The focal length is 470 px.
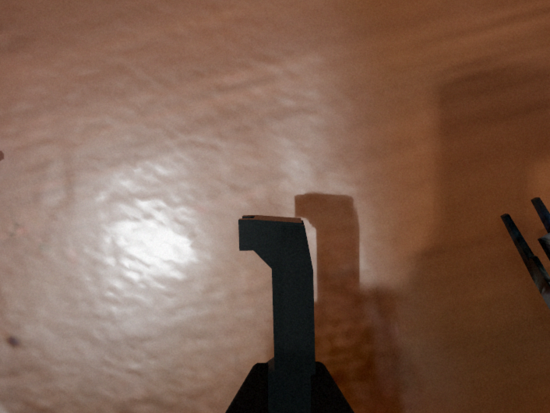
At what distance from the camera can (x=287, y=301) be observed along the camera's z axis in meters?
0.10

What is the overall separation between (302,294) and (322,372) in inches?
0.69

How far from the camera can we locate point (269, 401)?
0.337 feet

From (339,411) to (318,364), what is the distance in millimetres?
22

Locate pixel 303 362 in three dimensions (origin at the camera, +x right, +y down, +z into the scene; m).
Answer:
(0.006, 0.033, 0.098)

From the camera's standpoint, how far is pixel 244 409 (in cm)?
8.4

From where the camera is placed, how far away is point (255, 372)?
101 mm

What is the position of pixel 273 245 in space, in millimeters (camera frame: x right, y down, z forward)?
(0, 8, 99)

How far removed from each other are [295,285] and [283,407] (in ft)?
0.09

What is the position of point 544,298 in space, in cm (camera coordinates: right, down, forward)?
(8.1, 2.8, 13.9)

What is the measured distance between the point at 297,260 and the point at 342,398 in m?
0.03

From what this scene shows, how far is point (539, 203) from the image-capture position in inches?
5.36

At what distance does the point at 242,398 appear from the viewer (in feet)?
0.29

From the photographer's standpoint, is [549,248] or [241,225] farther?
[549,248]

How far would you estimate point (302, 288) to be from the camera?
0.10m

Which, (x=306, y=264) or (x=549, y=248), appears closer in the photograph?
(x=306, y=264)

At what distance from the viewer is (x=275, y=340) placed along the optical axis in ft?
0.33

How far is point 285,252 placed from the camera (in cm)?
9.7

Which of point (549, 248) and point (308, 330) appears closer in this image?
point (308, 330)

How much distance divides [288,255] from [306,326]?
1.5cm

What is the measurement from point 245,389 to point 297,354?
0.043ft
